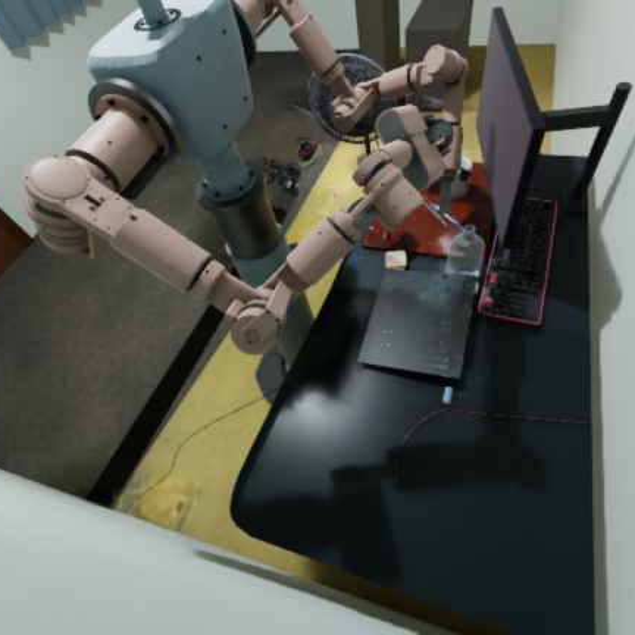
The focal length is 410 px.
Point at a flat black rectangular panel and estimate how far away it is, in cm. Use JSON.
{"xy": [400, 325], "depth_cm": 102.6}
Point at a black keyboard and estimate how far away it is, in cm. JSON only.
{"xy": [526, 256], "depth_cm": 108.7}
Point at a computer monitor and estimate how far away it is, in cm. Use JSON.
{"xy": [512, 109], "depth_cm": 89.0}
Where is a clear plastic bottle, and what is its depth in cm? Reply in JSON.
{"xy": [463, 247], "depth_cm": 100.2}
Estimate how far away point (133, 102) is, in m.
0.68
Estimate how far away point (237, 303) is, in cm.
63.2
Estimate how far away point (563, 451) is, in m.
0.83
